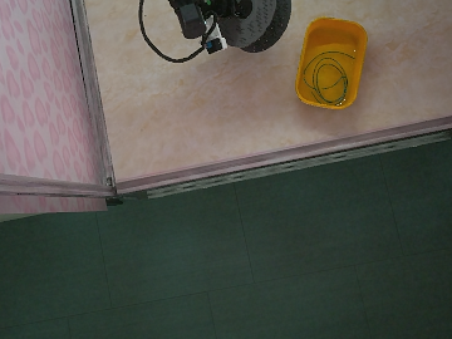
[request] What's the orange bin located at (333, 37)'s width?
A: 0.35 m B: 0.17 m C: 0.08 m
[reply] B
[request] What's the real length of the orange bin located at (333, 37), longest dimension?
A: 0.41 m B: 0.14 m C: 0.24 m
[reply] C
